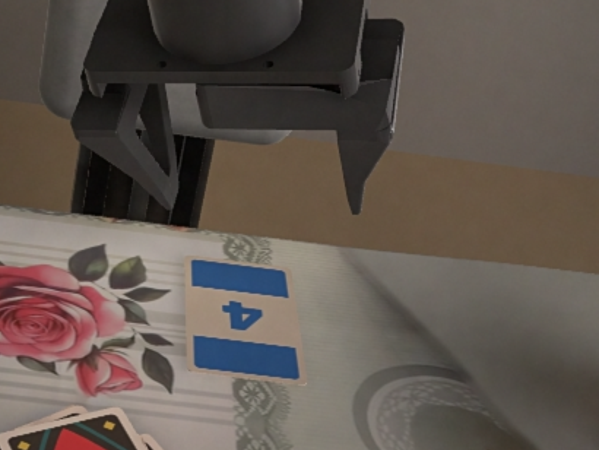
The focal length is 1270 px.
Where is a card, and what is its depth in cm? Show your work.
Position in the image: (238, 314)
Edges: (185, 320), (297, 320)
Size in the image = 297 - 185 = 112 px
Physical size: about 5.4 cm
Distance from the camera = focal length * physical size / size in the image = 1270 * 5.4 / 112 = 61.2 cm
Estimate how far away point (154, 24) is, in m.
0.477
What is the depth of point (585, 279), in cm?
67.0
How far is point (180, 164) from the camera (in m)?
0.962
